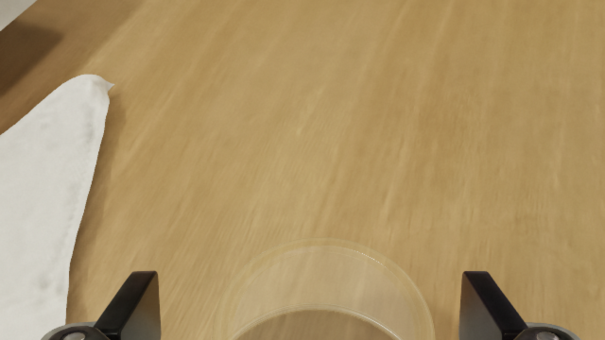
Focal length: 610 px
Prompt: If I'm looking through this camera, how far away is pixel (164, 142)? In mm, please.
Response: About 308mm

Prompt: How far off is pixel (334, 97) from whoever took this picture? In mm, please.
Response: About 331mm

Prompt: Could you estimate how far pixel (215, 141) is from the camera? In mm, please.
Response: About 309mm

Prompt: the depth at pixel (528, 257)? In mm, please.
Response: About 264mm

